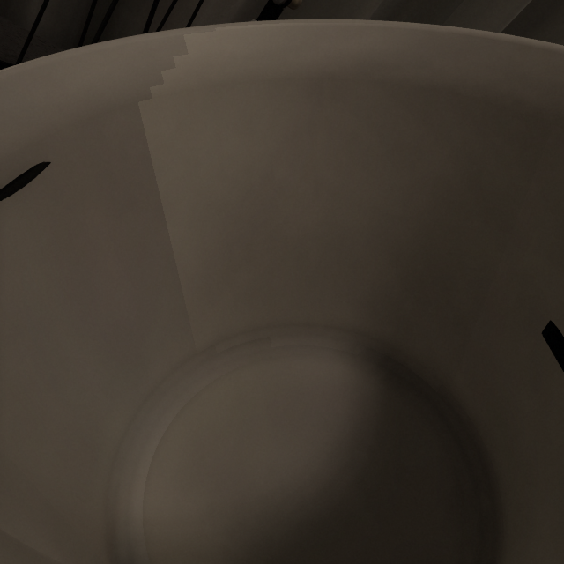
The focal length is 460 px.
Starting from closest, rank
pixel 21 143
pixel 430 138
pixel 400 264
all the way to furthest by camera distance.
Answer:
pixel 21 143 < pixel 430 138 < pixel 400 264

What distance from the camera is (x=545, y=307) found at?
78mm

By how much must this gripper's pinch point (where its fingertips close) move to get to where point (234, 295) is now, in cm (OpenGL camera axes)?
(-1.5, 0.4, -3.2)

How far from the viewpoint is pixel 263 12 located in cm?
33.3

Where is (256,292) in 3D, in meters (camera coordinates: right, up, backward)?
(-0.007, -0.003, -0.121)

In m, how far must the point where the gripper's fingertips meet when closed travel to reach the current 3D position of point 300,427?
0.039

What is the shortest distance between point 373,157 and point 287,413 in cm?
6.5

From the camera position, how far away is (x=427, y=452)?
4.21 inches

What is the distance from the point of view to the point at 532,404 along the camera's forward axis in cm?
8.3

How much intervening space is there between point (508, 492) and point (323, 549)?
3.8 centimetres

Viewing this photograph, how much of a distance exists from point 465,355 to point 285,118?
6.5cm

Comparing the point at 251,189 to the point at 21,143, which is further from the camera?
the point at 251,189

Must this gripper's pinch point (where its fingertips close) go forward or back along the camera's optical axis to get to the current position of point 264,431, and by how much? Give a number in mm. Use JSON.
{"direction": "forward", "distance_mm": 26}

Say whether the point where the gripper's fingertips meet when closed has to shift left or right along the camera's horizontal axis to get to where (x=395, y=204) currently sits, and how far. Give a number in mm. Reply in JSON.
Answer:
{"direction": "right", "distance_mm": 22}

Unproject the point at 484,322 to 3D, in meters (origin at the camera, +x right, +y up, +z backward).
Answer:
(0.042, -0.008, -0.094)

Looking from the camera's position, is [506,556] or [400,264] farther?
[400,264]

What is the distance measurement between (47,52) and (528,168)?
0.451 metres

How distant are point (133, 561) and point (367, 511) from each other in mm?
49

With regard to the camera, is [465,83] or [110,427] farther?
[110,427]

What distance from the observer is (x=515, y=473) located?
0.286 ft

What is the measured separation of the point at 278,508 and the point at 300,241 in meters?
0.060

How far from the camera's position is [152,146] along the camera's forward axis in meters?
0.086

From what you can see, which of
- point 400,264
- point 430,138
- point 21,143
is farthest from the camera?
point 400,264

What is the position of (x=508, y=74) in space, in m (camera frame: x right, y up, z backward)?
(0.036, 0.033, -0.073)

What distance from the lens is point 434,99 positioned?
0.269 feet

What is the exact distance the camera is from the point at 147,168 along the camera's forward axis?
0.286ft

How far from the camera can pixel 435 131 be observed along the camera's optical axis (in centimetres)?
8.5
